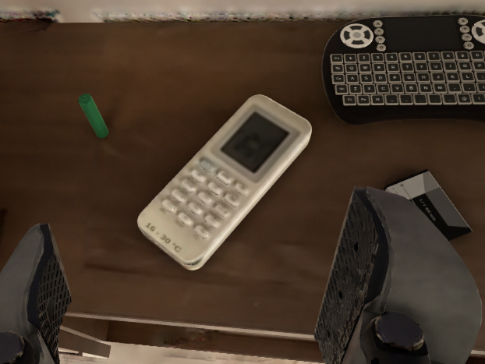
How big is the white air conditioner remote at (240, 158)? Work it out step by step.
Actual size ≈ 13.6 cm
Edges: (162, 250), (286, 107)
Size in the image = √((286 - 162)² + (250 - 107)²) = 189 px
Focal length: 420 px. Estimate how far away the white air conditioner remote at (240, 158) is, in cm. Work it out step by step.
Depth = focal length × actual size / size in the image = 420 × 13.6 / 189 = 30.2 cm
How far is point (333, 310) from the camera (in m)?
0.115
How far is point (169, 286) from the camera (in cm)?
28.7
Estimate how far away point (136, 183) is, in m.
0.321
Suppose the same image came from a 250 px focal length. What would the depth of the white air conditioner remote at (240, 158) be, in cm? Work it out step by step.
Depth = focal length × actual size / size in the image = 250 × 13.6 / 189 = 18.0 cm
